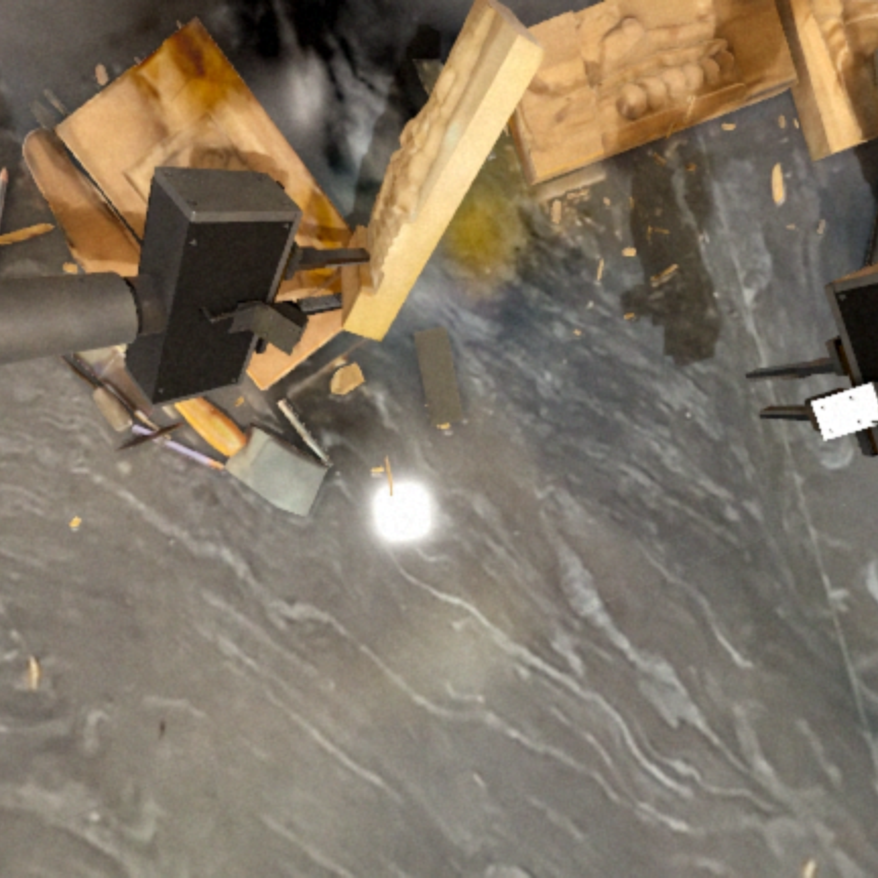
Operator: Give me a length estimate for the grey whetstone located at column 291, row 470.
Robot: around 9.5 centimetres
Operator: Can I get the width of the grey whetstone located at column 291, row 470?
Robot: around 6.5 centimetres
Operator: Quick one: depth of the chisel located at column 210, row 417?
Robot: around 56.8 centimetres
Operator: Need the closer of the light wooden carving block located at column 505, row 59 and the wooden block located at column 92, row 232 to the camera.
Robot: the light wooden carving block
